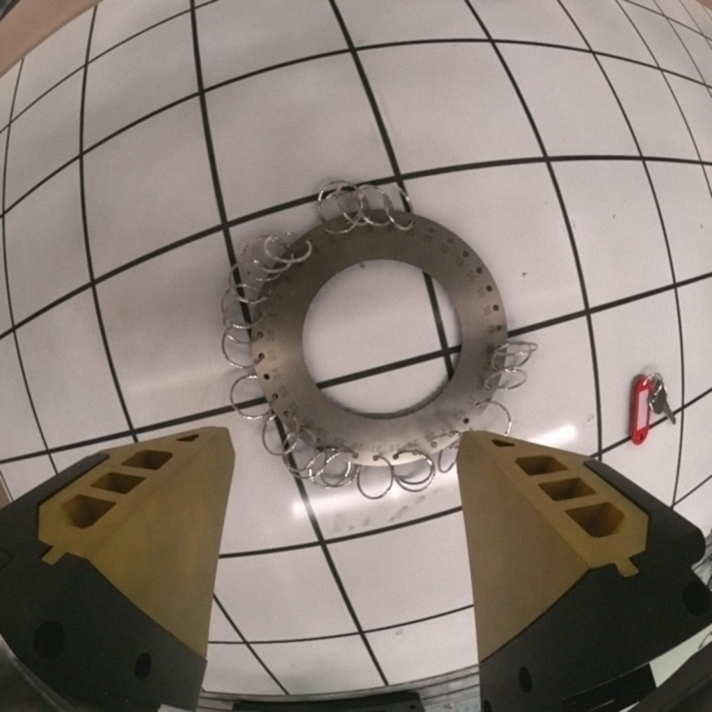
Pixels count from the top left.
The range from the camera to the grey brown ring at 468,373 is 186 mm.
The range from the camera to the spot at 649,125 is 169 mm.
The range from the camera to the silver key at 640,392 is 190 mm.
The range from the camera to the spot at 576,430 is 197 mm.
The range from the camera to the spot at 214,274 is 181 mm.
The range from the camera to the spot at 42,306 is 180 mm.
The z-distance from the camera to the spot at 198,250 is 179 mm.
